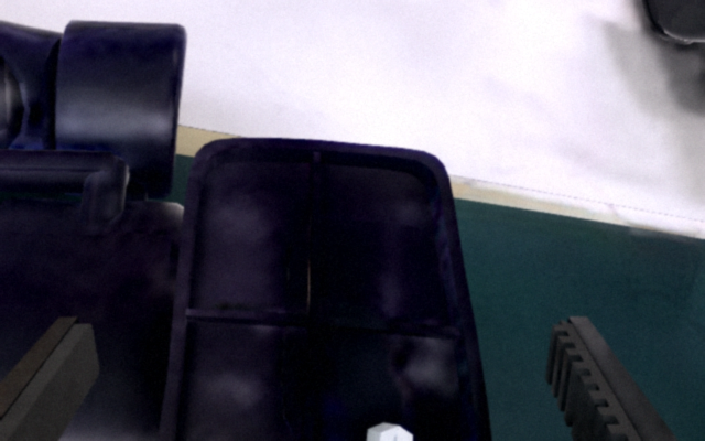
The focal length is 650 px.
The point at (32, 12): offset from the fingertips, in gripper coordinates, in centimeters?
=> Move 13.4 centimeters left, 4.7 centimeters up and 18.9 centimeters forward.
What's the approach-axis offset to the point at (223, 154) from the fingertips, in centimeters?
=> Looks like 2.4 centimeters.
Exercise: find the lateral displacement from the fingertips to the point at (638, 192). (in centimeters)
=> For the point at (638, 192): 19.6 centimeters right.
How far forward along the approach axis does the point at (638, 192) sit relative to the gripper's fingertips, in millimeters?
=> Close to 301 millimeters.
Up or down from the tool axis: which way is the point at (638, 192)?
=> For pointing at the point at (638, 192), the required vertical shift in gripper coordinates is down.
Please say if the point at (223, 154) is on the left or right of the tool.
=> The answer is left.
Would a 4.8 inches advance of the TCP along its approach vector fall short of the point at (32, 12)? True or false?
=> true
